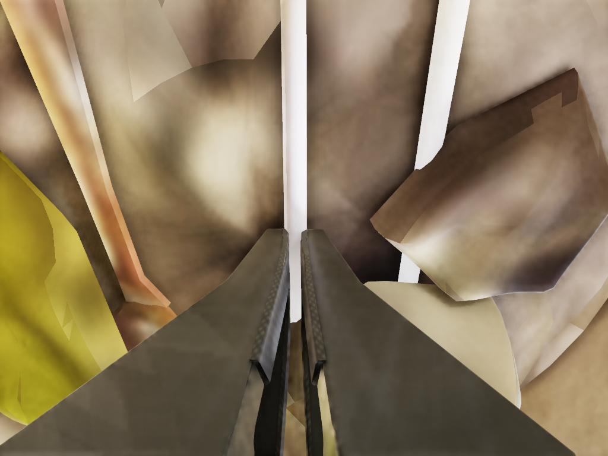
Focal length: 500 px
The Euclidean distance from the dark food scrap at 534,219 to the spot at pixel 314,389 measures 2.3 in.
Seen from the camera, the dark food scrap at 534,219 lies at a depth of 4.2 in.
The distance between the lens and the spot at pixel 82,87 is 3.7 in.
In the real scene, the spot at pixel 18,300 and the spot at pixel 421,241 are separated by 3.5 in, point to point.
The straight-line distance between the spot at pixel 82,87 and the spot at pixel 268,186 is 1.7 in.
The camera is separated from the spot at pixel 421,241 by 4.2 in.
